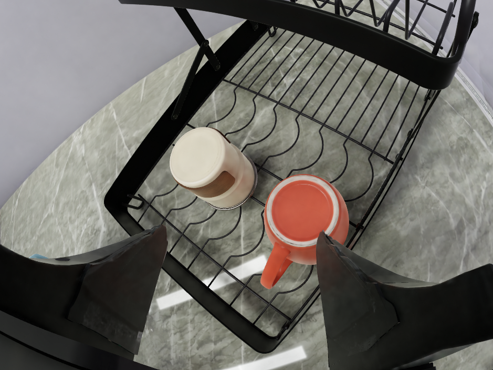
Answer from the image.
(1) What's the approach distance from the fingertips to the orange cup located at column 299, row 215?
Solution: 0.044 m ahead.
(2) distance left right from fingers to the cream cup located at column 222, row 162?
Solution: Approximately 0.025 m to the left.
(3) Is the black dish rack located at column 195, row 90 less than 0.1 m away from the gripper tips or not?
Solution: No.
